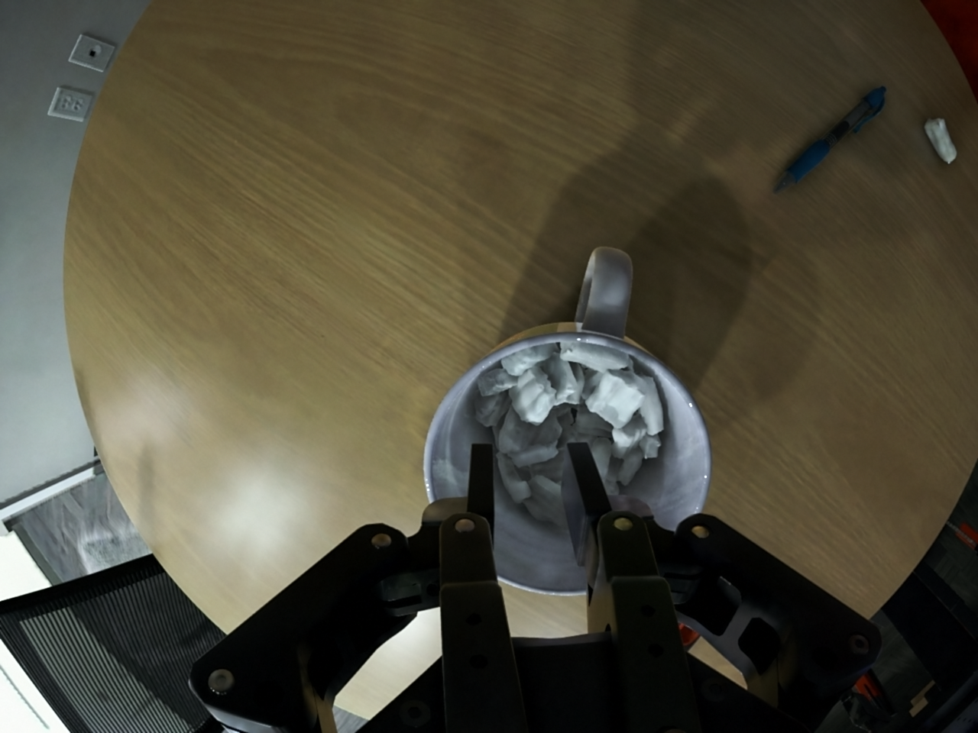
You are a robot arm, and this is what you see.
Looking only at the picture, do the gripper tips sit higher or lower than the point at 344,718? In the picture, the gripper tips appear higher than the point at 344,718.
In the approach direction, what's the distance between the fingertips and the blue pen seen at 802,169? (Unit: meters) Roughly 0.099 meters.
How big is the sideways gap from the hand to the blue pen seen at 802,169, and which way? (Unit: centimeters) Probably 16.9 centimeters right.
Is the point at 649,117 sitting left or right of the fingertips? Right!
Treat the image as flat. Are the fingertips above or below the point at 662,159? In the image, the fingertips are below the point at 662,159.
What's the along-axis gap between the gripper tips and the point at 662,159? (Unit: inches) That'd be 4.9 inches.
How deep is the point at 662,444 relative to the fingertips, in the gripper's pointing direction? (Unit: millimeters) 71 millimeters ahead.
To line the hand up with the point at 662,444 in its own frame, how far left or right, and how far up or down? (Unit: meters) Go 0.080 meters right and 0.035 meters down.
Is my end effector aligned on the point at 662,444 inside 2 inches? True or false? false
